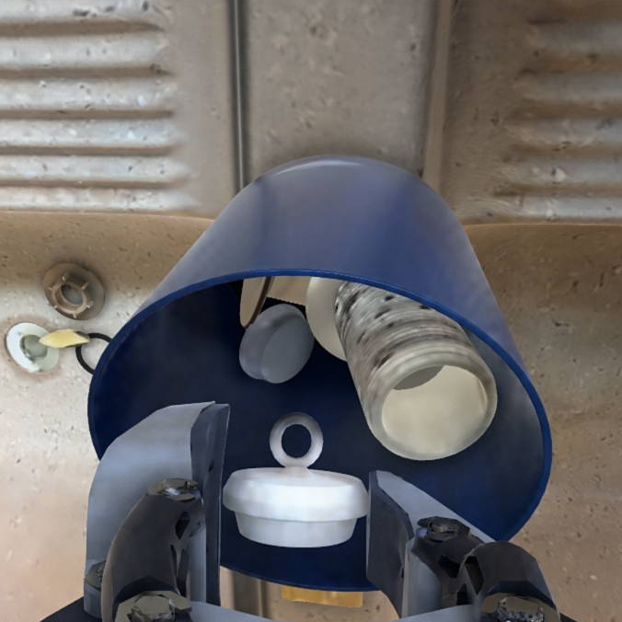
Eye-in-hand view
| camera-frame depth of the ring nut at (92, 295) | 60.8 cm |
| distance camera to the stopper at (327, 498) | 14.2 cm |
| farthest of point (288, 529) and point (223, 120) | Point (223, 120) |
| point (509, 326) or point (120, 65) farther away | Point (509, 326) |
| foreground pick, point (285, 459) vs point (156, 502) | Point (156, 502) |
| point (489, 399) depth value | 19.4 cm |
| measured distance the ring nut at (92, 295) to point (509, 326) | 36.9 cm |
